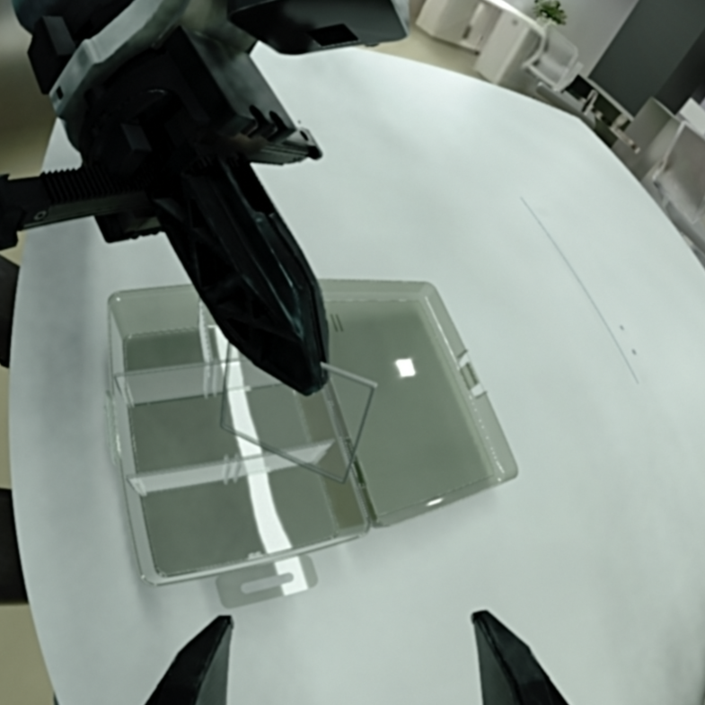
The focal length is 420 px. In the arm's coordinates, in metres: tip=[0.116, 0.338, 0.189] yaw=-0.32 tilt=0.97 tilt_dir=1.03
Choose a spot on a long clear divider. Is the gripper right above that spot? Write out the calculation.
Long clear divider: pixel (138, 391)
Spot straight below the gripper: (273, 600)
Error right in the picture ≈ -0.087 m
Error up in the picture ≈ 0.107 m
Picture right, in the arm's axes = (cos(yaw), sin(yaw)) = (cos(-0.32), sin(-0.32)) = (0.949, -0.315)
Picture up, in the arm's axes = (-sin(yaw), cos(yaw)) = (0.315, 0.949)
Move = error right × picture right + error up × picture up = -0.087 × (0.949, -0.315) + 0.107 × (0.315, 0.949) = (-0.049, 0.129) m
Target = tip + move = (0.116, 0.338) + (-0.049, 0.129) = (0.067, 0.467) m
Distance to move = √((-0.049)² + 0.129²) = 0.138 m
Lined up (within 0.02 m)? 0.138 ≥ 0.02, so no
